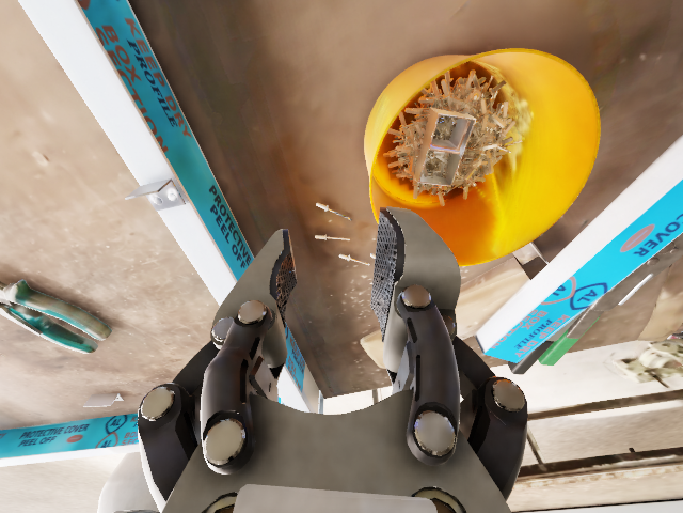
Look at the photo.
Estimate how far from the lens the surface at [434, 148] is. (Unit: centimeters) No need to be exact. ~20 cm
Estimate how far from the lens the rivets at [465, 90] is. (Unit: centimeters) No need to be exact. ~19 cm
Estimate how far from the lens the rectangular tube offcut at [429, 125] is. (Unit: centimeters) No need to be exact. ~20 cm
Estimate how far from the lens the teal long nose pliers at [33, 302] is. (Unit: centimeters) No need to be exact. ~31 cm
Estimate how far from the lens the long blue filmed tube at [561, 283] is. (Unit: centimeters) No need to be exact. ~26 cm
